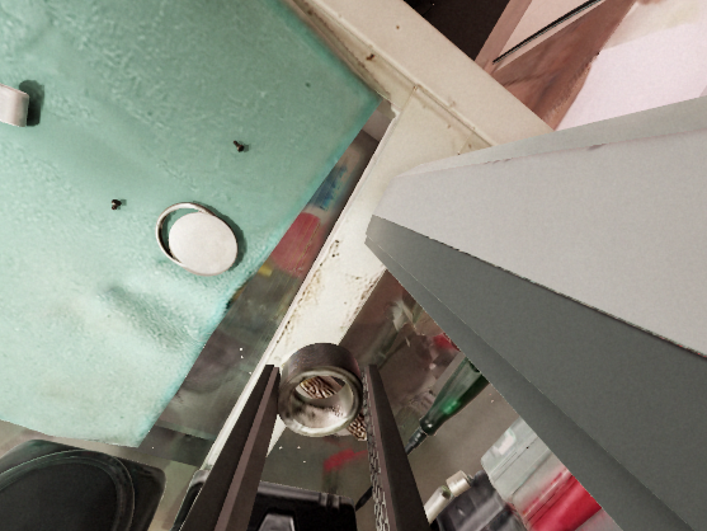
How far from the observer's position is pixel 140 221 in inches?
4.99

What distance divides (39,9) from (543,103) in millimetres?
460

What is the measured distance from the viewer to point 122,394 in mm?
159

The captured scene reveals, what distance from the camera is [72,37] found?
0.322 feet

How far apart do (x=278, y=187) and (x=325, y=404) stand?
0.127 m

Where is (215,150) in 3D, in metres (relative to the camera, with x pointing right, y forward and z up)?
(-0.077, 0.122, 0.064)

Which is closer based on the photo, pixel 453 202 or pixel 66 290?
pixel 453 202

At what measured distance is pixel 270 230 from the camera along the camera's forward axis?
0.465 ft

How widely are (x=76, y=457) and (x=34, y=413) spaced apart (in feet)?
0.144

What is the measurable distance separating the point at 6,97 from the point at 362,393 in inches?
8.49

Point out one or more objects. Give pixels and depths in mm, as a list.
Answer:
- green screwdriver [469, 384]: 184 mm
- grey ring [292, 404]: 120 mm
- silver metal disc [212, 235]: 133 mm

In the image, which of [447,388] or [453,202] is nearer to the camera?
[453,202]

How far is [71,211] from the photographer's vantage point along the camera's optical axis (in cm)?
11.9

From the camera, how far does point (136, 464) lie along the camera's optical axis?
176mm

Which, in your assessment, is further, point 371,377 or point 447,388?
point 447,388

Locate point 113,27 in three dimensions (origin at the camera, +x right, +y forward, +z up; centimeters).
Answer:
(-11.4, 10.0, 11.3)

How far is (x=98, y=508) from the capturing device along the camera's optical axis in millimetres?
142

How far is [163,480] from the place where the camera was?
180 mm
